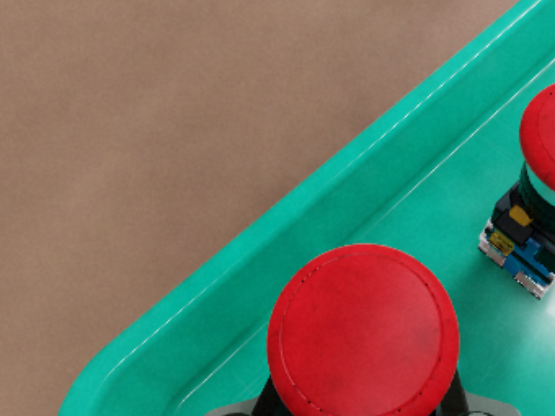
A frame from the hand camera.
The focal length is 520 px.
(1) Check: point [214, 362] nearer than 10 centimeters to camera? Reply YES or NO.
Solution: NO
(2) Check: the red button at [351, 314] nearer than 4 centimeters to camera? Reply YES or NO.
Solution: NO
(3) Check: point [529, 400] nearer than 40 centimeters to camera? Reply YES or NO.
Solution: YES
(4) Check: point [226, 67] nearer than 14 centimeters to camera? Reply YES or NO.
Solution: NO
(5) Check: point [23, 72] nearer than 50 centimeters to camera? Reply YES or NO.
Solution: YES
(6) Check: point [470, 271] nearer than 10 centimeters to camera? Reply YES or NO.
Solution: NO
